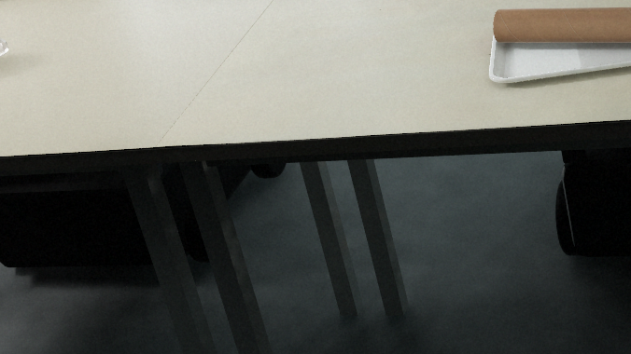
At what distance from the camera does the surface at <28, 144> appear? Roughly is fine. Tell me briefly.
Looks like 2.2 m.
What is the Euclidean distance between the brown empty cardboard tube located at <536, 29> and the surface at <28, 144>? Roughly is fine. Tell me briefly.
~0.8 m
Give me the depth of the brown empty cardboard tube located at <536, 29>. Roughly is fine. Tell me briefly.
Looks like 2.1 m.
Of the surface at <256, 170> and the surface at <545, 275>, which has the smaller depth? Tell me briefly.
The surface at <545, 275> is in front.
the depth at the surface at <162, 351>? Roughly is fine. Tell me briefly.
About 3.0 m from the camera.
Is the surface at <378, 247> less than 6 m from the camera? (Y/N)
Y
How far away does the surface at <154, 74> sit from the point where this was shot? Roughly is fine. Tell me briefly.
About 2.4 m.
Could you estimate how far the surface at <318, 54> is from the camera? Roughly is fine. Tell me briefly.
Depth: 2.3 m.
